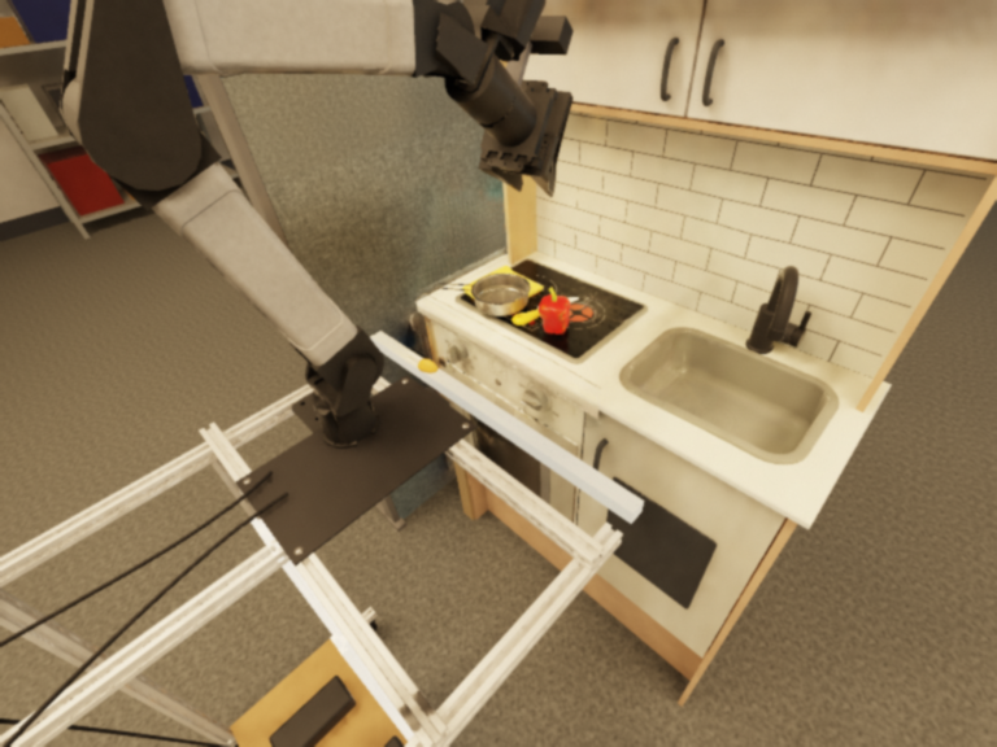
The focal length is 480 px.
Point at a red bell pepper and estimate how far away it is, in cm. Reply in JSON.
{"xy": [557, 308], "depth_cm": 71.3}
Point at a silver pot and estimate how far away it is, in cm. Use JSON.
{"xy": [496, 295], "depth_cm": 83.5}
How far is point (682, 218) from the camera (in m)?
0.72
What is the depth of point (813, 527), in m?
1.21
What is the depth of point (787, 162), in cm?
58.3
